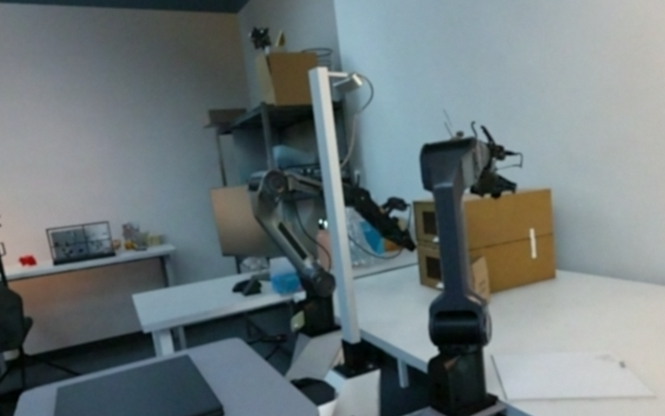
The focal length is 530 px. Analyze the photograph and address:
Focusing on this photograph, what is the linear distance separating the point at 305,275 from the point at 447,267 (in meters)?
0.581

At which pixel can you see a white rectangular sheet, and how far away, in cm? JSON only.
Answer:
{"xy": [570, 384], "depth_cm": 83.4}

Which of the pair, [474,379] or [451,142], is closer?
[474,379]

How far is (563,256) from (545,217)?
21.2 centimetres

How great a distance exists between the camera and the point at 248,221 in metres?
2.164

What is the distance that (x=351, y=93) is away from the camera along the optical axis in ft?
9.536

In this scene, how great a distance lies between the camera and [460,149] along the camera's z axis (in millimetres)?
851

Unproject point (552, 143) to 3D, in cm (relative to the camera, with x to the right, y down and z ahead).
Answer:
(71.8, -21.2, 166.3)

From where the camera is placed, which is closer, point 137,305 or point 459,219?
point 459,219

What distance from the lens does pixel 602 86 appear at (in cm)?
146.9

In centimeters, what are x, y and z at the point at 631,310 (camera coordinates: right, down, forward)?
(72.1, 24.4, 116.8)

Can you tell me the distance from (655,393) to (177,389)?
2.612 feet

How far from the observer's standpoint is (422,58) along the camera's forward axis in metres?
2.270

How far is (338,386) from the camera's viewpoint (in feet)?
3.438

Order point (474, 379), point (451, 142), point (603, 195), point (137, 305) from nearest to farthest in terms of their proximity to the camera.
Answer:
1. point (474, 379)
2. point (451, 142)
3. point (603, 195)
4. point (137, 305)

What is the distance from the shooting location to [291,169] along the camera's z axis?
9.167ft

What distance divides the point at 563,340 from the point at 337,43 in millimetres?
2293

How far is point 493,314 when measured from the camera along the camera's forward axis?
129.9cm
